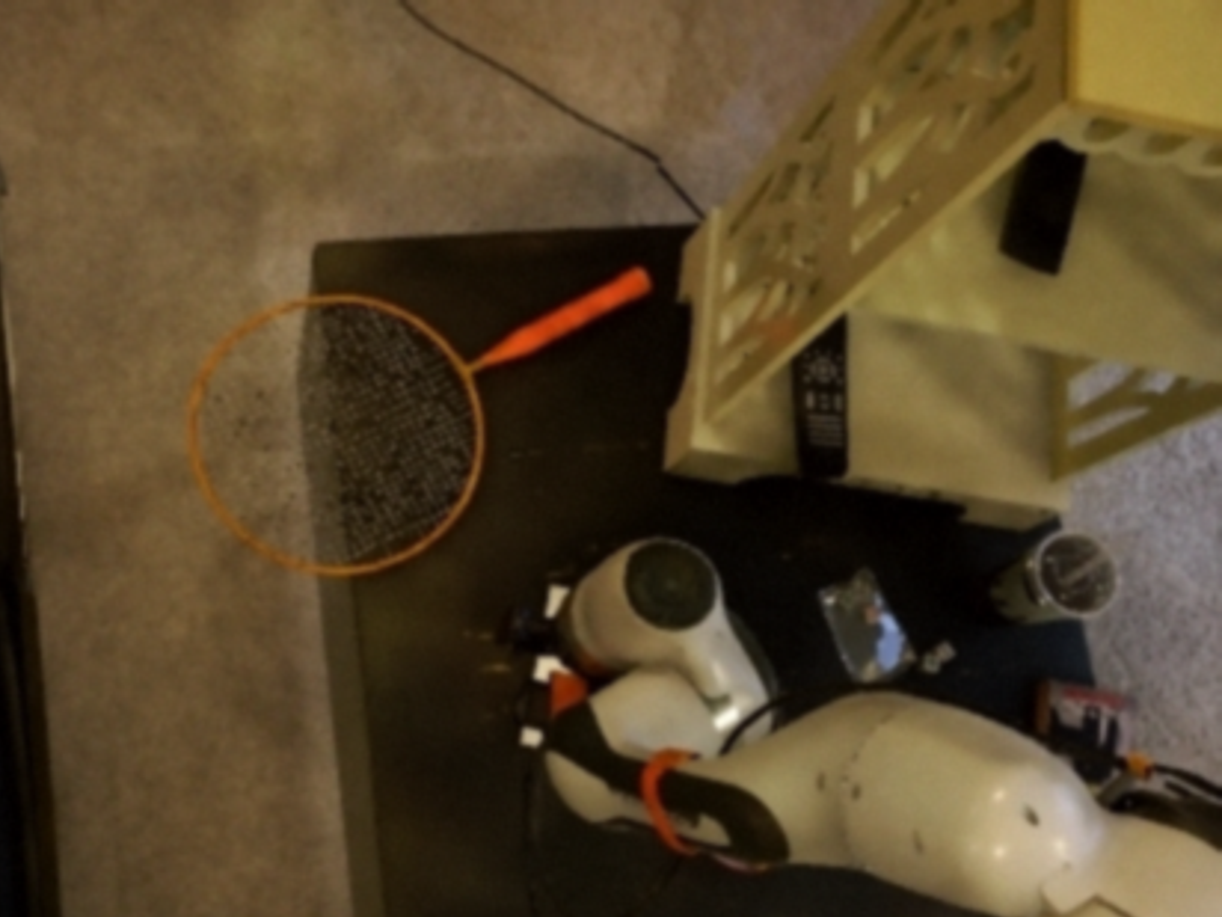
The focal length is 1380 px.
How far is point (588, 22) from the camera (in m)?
2.027
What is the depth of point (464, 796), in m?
1.369
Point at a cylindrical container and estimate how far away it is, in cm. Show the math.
Location: (998, 597)
Endpoints: (993, 567), (1017, 624)
Apparent size = √((1017 - 993)² + (624 - 567)²) = 62 px
Physical size ≈ 6.3 cm
Depth = focal length × physical size / apparent size = 1380 × 6.3 / 62 = 140.2 cm
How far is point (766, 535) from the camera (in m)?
1.481
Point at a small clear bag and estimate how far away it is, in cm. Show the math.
Location: (861, 651)
Endpoints: (836, 643), (892, 616)
Apparent size = √((892 - 836)² + (643 - 616)²) = 62 px
Physical size ≈ 6.9 cm
Depth = focal length × physical size / apparent size = 1380 × 6.9 / 62 = 153.6 cm
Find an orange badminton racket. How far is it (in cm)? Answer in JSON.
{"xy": [532, 339], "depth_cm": 145.6}
